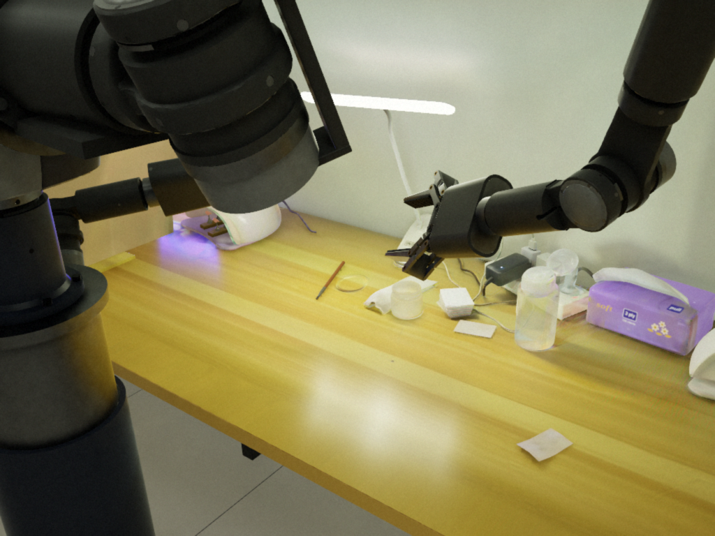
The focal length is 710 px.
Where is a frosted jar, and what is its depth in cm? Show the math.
Pixel: (402, 302)
Edges: (391, 299), (422, 299)
Span in pixels = 422 - 391 = 31 px
Physical span ~ 5.1 cm
Distance = focal length * physical span / span in pixels = 710 * 5.1 / 31 = 116.8 cm
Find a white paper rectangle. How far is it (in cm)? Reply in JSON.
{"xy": [551, 440], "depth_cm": 85.3}
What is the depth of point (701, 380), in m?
0.943
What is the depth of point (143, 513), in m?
0.952
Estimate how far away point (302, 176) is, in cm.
49.9
